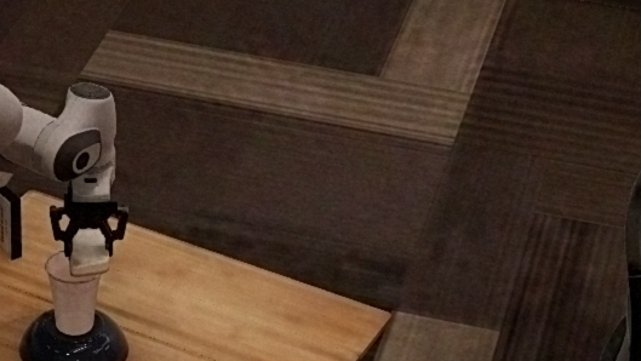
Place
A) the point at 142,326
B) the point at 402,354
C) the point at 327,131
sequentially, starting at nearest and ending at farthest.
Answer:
the point at 142,326
the point at 402,354
the point at 327,131

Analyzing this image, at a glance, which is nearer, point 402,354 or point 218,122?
point 402,354

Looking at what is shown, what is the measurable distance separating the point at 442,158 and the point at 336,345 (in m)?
1.57

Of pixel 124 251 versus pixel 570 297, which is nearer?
pixel 124 251

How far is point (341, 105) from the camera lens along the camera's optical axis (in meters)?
5.81

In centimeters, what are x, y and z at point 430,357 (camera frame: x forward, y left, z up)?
(494.8, -24.4, -39.2)

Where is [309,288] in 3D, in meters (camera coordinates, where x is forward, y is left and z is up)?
(4.270, 0.021, -0.207)

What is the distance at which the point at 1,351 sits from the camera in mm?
4051

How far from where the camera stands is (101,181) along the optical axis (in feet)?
12.41

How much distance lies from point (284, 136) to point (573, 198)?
74.8 centimetres

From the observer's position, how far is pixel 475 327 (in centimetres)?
505.1

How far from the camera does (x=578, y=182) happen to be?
5.58 metres

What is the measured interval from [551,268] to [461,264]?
21.4cm

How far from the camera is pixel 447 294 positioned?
5.15m

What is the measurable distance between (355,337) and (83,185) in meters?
0.66

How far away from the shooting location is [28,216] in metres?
4.41

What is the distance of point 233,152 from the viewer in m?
5.60
